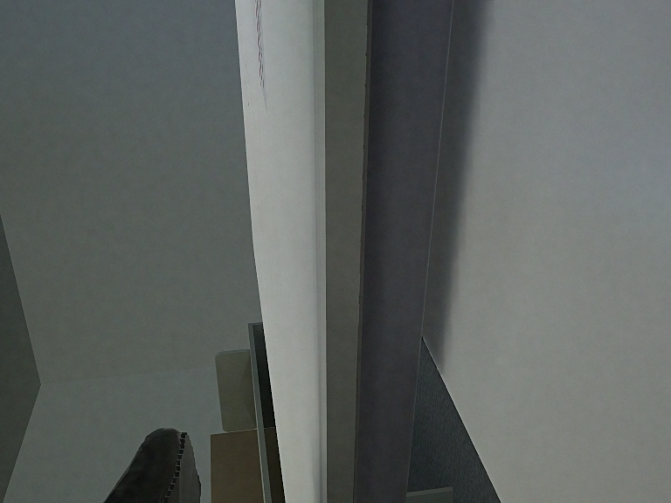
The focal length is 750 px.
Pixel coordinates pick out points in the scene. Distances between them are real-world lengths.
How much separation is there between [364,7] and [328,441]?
5.4 cm

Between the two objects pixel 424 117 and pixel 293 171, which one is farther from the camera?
pixel 293 171

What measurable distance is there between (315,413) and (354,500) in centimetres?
1.6

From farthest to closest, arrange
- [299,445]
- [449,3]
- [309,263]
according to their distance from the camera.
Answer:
[299,445], [309,263], [449,3]

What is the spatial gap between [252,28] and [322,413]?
103mm

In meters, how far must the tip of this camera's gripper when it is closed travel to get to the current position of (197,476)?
0.023

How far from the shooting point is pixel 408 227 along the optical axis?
0.255ft

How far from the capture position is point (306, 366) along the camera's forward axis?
0.106 metres

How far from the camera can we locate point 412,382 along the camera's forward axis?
0.092 meters

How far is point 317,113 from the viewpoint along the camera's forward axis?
0.227 ft

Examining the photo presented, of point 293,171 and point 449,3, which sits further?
point 293,171

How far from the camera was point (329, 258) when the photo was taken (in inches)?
3.02

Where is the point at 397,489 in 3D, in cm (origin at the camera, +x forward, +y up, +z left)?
(10.4, -3.3, -0.9)

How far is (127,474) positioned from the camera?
3.56 inches

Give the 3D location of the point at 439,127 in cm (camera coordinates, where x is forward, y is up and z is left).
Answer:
(7.3, 1.2, -1.0)

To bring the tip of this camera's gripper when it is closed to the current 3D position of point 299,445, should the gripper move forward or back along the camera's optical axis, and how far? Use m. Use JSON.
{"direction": "forward", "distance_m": 0.033}

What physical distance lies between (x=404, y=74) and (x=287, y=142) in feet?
0.124

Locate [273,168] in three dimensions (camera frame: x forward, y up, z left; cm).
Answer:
(14.0, 1.6, 1.2)

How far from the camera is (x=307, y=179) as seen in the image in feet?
0.264

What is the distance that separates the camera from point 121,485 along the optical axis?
0.088 m

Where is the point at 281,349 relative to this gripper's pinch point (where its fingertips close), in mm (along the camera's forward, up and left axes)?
(64, 6, 15)

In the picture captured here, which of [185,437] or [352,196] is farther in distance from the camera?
[185,437]

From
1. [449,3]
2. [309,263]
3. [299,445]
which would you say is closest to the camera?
[449,3]

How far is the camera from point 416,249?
0.080 meters
